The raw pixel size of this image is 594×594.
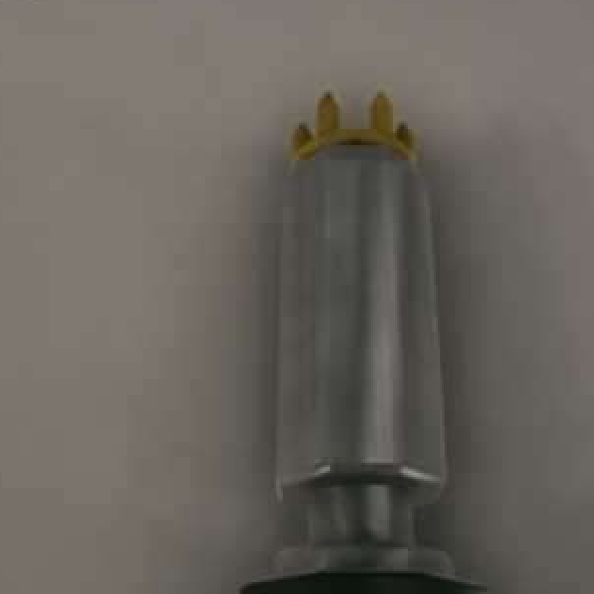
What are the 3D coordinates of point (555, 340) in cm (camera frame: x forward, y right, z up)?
(12.0, 3.8, -0.7)

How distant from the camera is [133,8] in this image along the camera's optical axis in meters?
0.146

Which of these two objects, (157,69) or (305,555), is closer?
(305,555)

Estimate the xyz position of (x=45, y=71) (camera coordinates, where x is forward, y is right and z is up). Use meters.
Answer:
(0.140, -0.042, 0.038)

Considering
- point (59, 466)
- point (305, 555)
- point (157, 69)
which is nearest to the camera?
point (305, 555)

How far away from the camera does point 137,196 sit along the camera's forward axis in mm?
130

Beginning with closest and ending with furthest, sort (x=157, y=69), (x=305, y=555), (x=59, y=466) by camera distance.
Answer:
(x=305, y=555), (x=59, y=466), (x=157, y=69)

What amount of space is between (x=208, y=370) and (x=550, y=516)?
52mm

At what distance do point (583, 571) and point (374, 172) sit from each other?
60 millimetres

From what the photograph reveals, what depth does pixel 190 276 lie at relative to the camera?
0.408 ft

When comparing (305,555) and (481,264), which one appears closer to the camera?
(305,555)

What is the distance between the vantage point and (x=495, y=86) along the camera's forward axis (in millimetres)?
140

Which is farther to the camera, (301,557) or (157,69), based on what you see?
(157,69)

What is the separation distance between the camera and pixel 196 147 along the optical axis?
0.134 metres

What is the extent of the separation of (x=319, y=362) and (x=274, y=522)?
2.7 cm

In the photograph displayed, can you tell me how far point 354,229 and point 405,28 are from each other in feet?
0.188

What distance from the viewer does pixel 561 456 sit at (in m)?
0.113

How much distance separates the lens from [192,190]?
131mm

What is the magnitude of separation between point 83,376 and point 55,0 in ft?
0.230

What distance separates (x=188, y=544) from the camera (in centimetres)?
10.7

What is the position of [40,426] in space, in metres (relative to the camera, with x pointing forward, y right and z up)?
(0.114, -0.036, -0.018)

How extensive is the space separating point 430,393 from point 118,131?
0.230ft

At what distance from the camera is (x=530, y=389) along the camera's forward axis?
0.117m
